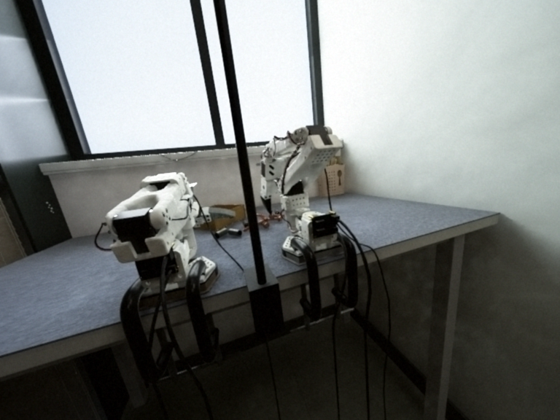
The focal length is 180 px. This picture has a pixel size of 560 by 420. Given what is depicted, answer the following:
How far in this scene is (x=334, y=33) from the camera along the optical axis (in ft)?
2.767

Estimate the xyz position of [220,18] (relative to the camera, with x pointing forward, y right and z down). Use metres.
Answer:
(0.179, -0.058, -0.187)

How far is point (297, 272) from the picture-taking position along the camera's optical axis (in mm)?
292

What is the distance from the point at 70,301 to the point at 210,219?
9.18 inches

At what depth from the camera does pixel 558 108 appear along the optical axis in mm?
336

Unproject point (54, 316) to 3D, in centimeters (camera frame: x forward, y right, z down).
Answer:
(24.9, -30.6, 14.4)

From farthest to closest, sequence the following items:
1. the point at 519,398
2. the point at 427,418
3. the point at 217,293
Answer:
the point at 427,418
the point at 519,398
the point at 217,293

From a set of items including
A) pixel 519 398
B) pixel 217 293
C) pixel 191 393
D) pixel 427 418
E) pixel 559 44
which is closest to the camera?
pixel 217 293

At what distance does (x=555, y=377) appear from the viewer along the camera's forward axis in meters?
0.394

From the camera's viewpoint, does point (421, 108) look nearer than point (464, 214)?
No

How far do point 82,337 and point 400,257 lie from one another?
86.1 cm

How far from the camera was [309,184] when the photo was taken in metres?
0.364

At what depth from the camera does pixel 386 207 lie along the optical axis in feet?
1.924

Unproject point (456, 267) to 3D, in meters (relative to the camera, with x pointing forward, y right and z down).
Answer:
(0.482, 0.463, 0.152)

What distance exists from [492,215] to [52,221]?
1259 mm

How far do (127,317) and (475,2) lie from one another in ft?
2.848

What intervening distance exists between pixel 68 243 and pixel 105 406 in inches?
24.75

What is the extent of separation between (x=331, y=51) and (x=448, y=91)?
631 mm

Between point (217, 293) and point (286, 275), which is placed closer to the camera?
point (217, 293)

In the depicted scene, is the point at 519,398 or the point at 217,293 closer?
the point at 217,293

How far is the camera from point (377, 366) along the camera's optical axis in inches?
32.40

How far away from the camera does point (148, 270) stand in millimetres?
216

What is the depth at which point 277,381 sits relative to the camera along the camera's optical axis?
2.656 ft
